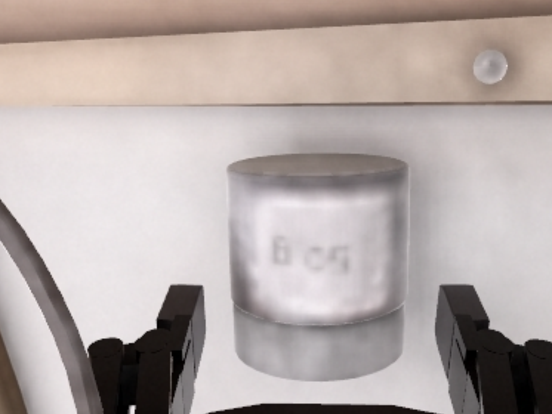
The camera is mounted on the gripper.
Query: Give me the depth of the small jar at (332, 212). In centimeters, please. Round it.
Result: 17 centimeters
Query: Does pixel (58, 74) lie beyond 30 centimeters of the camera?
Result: No
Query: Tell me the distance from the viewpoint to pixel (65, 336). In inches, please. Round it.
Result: 3 inches
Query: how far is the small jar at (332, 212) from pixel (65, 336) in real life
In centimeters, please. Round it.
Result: 9 centimeters
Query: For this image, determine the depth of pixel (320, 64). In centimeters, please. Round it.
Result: 19 centimeters
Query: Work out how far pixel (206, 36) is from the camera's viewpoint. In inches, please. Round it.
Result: 8 inches
